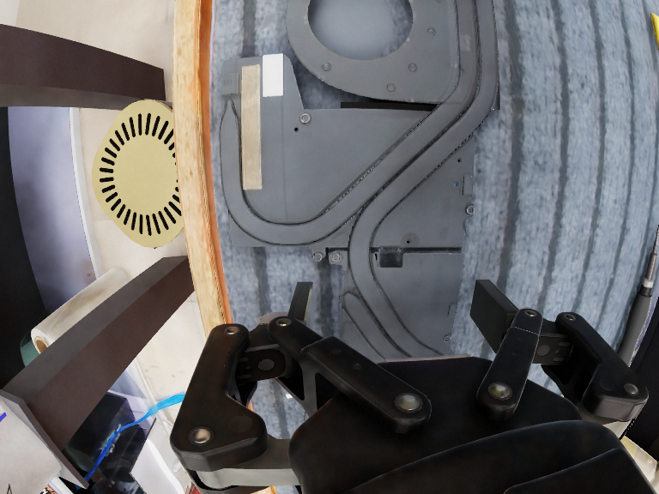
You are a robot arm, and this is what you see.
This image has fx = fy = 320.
The dark grey screwdriver at (639, 303) has a depth from the camera of 6.4 inches.
Between pixel (123, 179) and pixel (349, 262), the more distant from the lens is pixel (123, 179).
Seen from the camera, of pixel (141, 93) and pixel (576, 72) the further one is pixel (141, 93).
Straight-line distance, pixel (335, 414) to the dark grey screwdriver at (639, 303): 10.2 inches.
